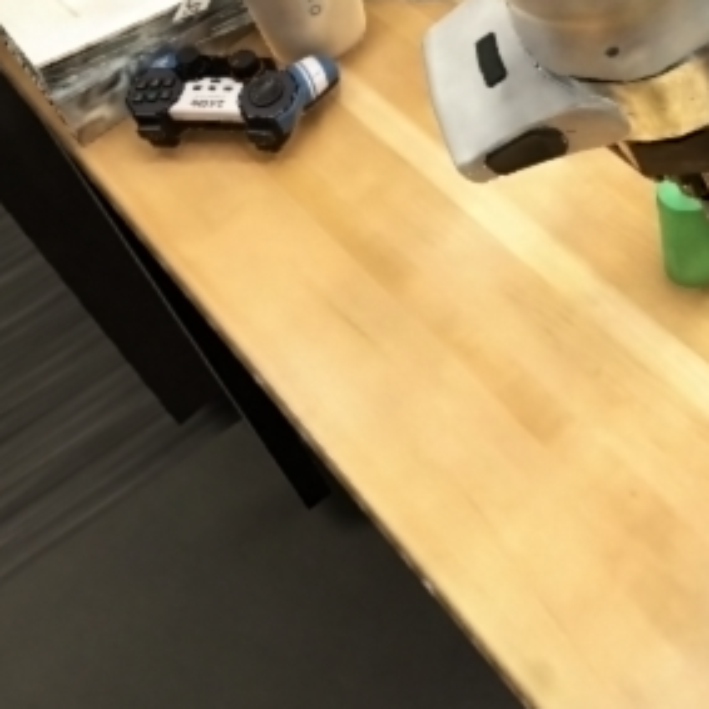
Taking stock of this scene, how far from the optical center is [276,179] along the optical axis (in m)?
0.843

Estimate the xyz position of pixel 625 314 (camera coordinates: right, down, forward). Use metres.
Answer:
(0.167, -0.025, 0.692)

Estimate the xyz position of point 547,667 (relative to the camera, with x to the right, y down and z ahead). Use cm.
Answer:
(9.9, 15.9, 58.5)

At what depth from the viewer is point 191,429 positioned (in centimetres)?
208.1

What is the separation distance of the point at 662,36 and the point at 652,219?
39.5 centimetres

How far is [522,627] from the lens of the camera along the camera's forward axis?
60.1 centimetres

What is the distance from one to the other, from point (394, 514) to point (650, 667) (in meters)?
0.168

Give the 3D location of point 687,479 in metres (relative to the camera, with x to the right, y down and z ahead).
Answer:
(0.184, 0.069, 0.619)

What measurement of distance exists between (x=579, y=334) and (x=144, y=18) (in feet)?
1.434

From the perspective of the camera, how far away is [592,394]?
0.667 m

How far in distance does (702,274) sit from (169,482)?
1471 millimetres

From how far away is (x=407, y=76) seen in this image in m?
0.869

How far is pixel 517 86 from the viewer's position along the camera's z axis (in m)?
0.398

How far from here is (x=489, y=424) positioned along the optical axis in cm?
67.5

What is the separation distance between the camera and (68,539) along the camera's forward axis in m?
2.017

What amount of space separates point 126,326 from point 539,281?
3.850ft

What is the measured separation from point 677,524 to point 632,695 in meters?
0.094

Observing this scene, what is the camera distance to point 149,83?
875mm
